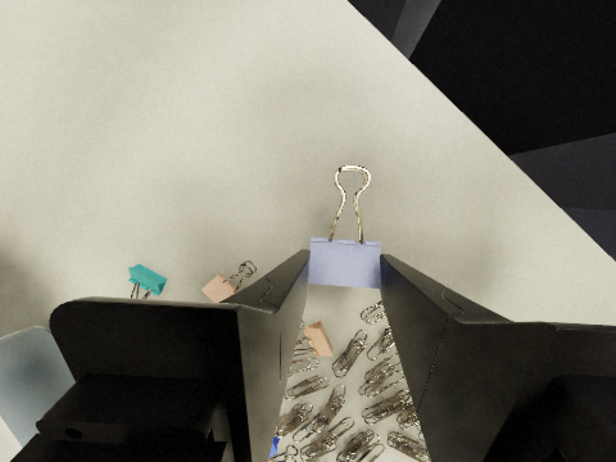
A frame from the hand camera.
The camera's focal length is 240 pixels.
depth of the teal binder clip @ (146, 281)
approximately 0.153 m

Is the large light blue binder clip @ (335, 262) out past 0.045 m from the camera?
yes

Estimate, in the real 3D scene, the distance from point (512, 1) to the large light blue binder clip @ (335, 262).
approximately 1.114 m

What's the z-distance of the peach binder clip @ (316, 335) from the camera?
approximately 0.147 m

